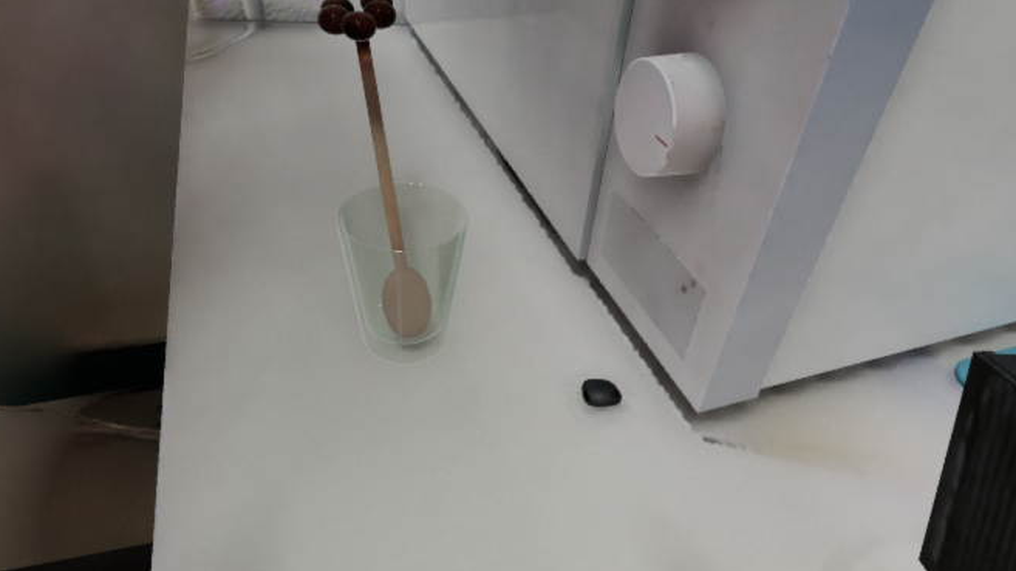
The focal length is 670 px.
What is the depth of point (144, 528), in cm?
98.7
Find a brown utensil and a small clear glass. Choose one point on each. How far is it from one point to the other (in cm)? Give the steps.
Brown utensil: pixel (375, 10), depth ≈ 24.5 cm
Small clear glass: pixel (393, 300), depth ≈ 24.3 cm
Difference in the image plane ≈ 10.6 cm
Depth difference = 24.5 − 24.3 = 0.2 cm
Total distance = √(difference in the image plane² + depth difference²) = √(10.6² + 0.2²) = 10.6 cm
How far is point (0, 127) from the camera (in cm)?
87.7
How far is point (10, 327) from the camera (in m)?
1.046
